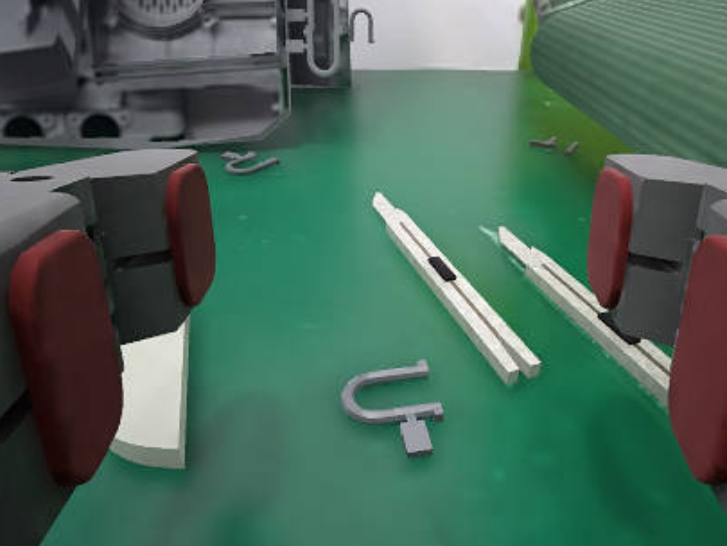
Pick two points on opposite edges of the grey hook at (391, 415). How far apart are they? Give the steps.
Physical size ~ 2.7 cm
Opposite edges: (360, 423), (441, 404)
Apparent size = sqrt((441 - 360)**2 + (423 - 404)**2) = 83 px
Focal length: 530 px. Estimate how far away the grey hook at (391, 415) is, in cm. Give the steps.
Depth = focal length * physical size / apparent size = 530 * 2.7 / 83 = 17.2 cm
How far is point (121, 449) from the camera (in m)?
0.161
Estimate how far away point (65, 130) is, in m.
0.380
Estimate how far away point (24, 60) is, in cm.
34.4
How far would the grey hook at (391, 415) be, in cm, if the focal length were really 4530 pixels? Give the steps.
Depth = focal length * physical size / apparent size = 4530 * 2.7 / 83 = 147.4 cm
